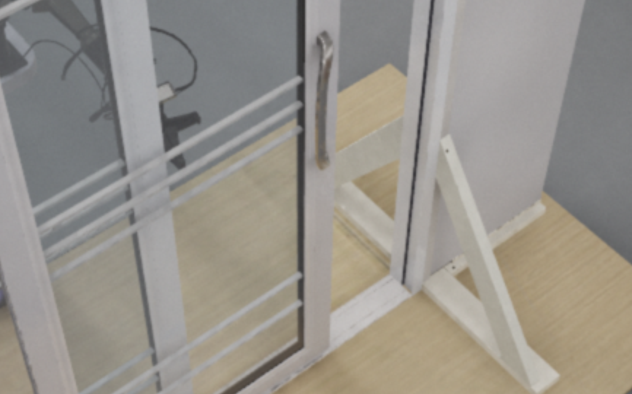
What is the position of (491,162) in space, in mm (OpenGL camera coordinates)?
(427, 84, -3218)

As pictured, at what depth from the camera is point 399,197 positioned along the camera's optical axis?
3.186 meters

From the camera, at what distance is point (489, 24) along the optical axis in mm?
2783

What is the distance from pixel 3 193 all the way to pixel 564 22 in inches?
57.31

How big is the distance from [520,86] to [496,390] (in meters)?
0.749

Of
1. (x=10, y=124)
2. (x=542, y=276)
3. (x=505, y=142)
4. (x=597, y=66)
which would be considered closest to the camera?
(x=10, y=124)

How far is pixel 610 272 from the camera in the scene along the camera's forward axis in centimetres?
346.4

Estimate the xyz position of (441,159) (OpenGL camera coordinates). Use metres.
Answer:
(0.286, 0.085, -3.001)

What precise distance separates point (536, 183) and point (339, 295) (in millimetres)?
600

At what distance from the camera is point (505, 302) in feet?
10.271

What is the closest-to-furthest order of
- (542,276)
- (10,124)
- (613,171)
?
(10,124)
(542,276)
(613,171)

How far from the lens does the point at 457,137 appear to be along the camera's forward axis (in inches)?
118.79

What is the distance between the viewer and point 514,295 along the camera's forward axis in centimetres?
341.4

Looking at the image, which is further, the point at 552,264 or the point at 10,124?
the point at 552,264

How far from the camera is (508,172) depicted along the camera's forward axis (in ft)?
10.903

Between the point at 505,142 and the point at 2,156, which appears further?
the point at 505,142

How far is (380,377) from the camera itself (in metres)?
3.256

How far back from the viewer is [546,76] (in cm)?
312.0

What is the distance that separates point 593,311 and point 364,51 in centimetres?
110.6

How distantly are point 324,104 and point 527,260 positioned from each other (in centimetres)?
122.0

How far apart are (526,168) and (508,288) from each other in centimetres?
31.6

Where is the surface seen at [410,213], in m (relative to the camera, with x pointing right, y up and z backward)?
(0.229, -0.040, -3.190)

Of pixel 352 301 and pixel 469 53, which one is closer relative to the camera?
pixel 469 53
